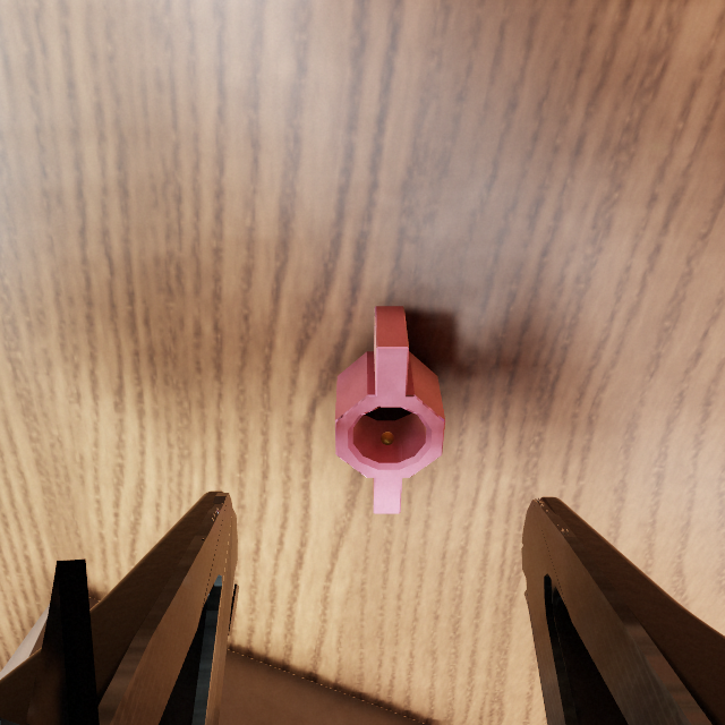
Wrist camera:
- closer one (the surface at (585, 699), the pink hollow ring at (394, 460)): the surface at (585, 699)
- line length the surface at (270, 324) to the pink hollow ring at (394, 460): 3.9 centimeters
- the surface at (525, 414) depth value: 14.3 centimeters
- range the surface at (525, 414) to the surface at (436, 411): 3.1 centimeters
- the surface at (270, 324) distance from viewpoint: 12.9 centimeters
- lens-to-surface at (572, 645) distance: 9.4 centimeters
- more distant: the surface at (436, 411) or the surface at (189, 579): the surface at (436, 411)
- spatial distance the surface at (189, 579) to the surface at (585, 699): 5.9 centimeters
